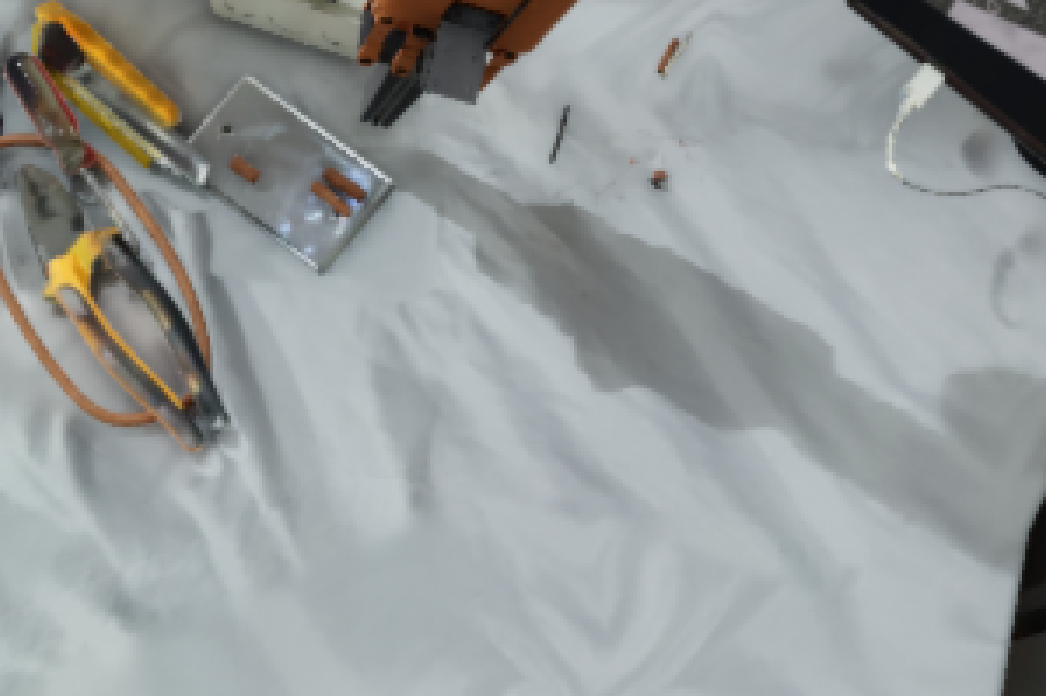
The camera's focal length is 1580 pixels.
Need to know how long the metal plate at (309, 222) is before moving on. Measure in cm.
11.2 cm.
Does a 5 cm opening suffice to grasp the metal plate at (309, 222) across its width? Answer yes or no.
No.
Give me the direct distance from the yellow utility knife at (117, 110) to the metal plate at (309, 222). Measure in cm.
13.0 cm.
